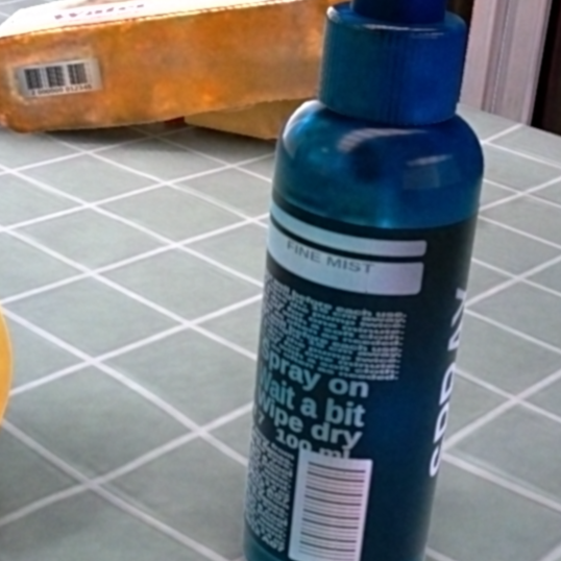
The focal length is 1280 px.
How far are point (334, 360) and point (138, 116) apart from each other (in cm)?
30.7

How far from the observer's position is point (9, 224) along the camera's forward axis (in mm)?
452

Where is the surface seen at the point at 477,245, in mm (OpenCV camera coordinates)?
(72, -13, 467)

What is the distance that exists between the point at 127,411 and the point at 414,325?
0.122 m

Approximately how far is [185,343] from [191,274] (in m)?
0.050

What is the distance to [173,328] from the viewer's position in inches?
15.28

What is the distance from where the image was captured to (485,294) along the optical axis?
1.405 feet

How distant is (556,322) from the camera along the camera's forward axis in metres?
0.412

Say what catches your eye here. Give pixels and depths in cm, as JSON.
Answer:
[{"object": "blue spray bottle", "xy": [339, 310], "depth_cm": 23.9}, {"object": "golden snack package", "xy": [51, 83], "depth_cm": 53.0}]

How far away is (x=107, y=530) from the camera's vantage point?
11.50 inches

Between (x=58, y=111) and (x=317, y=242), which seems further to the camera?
(x=58, y=111)

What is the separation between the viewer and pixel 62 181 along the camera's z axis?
0.495 meters

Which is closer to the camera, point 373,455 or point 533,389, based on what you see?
point 373,455

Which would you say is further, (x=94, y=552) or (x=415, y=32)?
(x=94, y=552)

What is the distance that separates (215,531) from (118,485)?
0.030 m

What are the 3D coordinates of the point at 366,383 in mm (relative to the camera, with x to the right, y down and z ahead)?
(16, 20, 244)

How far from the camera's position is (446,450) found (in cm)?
33.6

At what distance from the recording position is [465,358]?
0.384 metres
